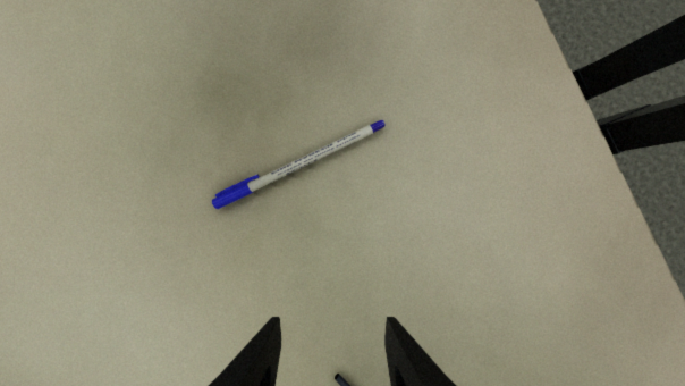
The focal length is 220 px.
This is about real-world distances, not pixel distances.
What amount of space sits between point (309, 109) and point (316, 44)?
6.1 cm

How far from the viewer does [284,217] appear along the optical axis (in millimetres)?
198

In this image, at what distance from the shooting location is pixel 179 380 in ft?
0.625

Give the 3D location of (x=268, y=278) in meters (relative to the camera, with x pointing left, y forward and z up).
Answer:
(0.068, 0.196, -0.076)

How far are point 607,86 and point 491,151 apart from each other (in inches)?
12.09

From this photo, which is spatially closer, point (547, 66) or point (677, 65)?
point (547, 66)

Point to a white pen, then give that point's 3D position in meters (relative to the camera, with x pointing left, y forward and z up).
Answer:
(361, 135), at (-0.015, 0.195, 0.050)

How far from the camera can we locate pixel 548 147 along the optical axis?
209 millimetres

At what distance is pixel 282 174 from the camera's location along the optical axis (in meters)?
0.191

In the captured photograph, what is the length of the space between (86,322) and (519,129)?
1.388 feet

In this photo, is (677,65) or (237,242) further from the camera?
(677,65)

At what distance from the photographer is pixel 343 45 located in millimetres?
205

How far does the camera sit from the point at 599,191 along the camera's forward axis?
210 mm

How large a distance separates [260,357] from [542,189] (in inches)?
9.96

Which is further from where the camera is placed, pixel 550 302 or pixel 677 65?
pixel 677 65

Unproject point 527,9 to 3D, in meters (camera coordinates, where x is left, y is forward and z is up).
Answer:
(-0.170, 0.213, 0.170)

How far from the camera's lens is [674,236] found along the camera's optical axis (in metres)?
0.990

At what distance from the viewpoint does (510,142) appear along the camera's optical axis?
0.208m
